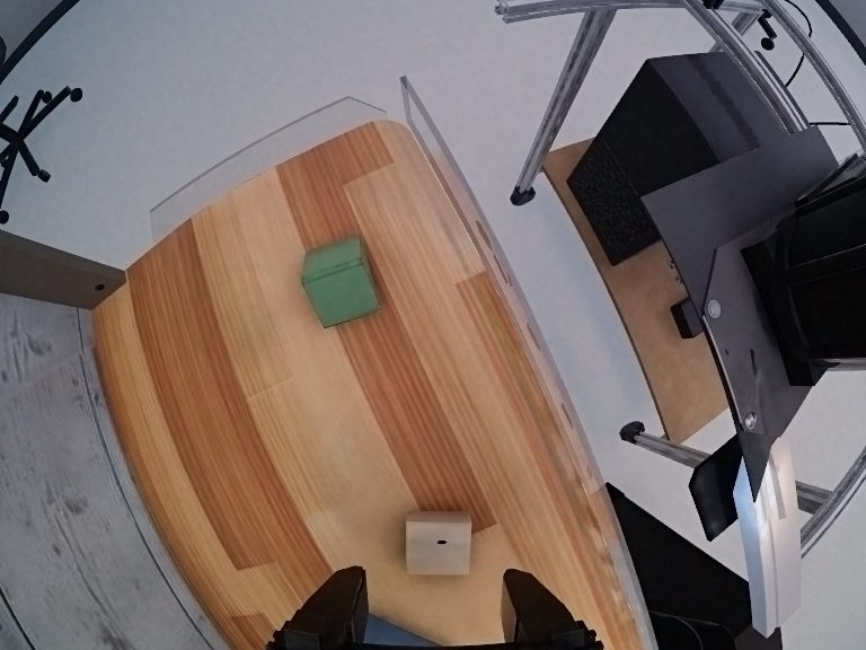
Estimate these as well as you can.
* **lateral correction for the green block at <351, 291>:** Left
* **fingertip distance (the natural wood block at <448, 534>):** 1.3 inches
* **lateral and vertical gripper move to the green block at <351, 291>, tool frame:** 1.5 inches to the left / 4.8 inches up
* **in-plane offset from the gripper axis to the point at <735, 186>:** 7.0 inches to the right / 7.4 inches up
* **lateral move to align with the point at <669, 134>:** 9.4 inches to the right
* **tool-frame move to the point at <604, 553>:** 3.6 inches to the right / 0.6 inches down / 1.7 inches forward
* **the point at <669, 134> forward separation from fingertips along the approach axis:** 5.8 inches
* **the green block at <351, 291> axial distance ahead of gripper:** 1.3 inches
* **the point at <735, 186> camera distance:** 6.4 inches
